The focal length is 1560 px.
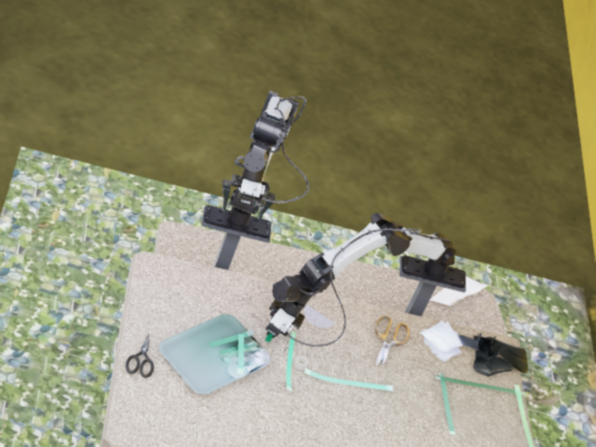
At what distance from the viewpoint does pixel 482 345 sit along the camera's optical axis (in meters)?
4.679

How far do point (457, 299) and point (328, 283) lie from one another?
2.975ft

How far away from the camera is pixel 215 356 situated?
14.414 feet

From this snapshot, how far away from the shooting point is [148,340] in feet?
14.300

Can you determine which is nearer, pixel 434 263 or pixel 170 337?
pixel 170 337

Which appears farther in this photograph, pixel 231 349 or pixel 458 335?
pixel 458 335

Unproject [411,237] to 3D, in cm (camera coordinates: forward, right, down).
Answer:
(449.9, 32.5, 3.9)

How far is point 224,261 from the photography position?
187.38 inches

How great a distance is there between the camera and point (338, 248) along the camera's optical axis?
14.405 ft

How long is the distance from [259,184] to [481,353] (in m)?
0.960

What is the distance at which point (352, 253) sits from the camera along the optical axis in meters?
4.378

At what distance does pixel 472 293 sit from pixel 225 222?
98.1 centimetres

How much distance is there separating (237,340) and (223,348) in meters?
0.058

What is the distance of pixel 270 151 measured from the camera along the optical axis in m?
4.179

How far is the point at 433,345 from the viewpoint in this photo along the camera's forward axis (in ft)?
15.325

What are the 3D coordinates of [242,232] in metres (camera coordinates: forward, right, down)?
(4.656, -0.165, 0.026)

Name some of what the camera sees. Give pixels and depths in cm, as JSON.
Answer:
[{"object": "dark scissors", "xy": [144, 346], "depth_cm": 433.7}, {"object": "white tissue", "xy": [445, 349], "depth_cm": 465.3}, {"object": "blue-green tray", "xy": [197, 349], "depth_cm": 439.2}, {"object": "light green strip", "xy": [391, 388], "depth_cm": 448.2}]
